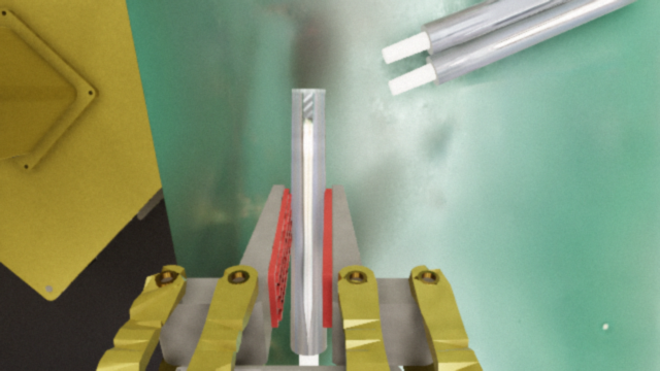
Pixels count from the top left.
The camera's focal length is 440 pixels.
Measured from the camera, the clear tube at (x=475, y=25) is 21.8 centimetres away.
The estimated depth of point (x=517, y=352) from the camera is 27.3 centimetres.
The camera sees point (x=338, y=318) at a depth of 12.1 centimetres.
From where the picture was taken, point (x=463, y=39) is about 22.2 centimetres away.
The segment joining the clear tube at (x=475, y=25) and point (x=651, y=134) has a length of 12.0 centimetres.
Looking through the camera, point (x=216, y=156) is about 24.7 centimetres away.
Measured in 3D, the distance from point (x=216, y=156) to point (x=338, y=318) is 15.2 centimetres.
